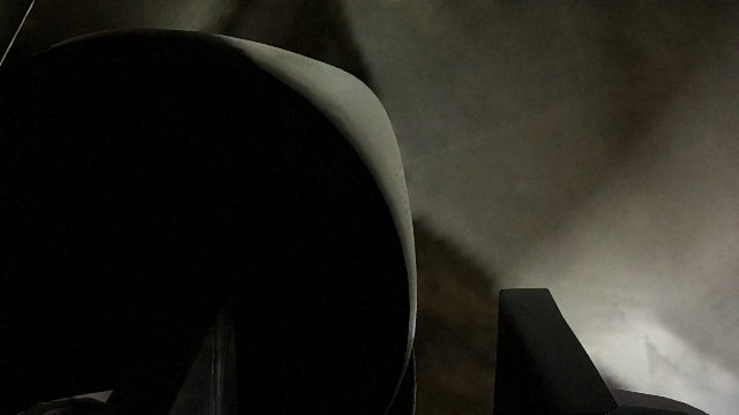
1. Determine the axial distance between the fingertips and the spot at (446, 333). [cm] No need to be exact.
17 centimetres
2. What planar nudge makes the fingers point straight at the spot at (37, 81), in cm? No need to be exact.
Left by 5 centimetres, up by 4 centimetres
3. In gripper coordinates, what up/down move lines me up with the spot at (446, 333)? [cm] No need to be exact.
Down by 7 centimetres
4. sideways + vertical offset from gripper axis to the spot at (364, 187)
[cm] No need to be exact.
Left by 0 centimetres, up by 2 centimetres
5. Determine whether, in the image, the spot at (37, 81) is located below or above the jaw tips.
Above
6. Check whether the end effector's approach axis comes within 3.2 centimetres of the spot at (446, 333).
No
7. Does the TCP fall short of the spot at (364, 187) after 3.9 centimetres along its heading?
No
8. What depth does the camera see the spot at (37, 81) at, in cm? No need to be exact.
14 centimetres
